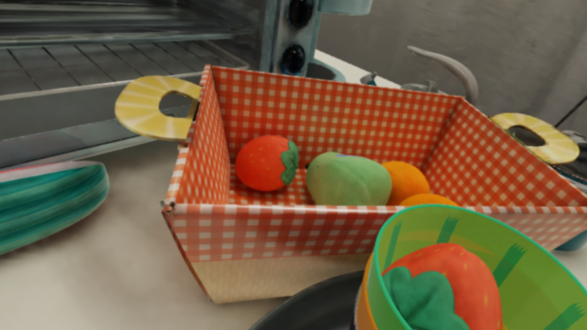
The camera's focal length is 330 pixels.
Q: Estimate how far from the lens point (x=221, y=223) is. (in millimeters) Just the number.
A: 157
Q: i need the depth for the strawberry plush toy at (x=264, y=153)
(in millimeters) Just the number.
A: 283
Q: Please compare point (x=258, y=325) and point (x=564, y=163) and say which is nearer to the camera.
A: point (x=258, y=325)
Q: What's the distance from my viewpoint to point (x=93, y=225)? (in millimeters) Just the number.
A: 263
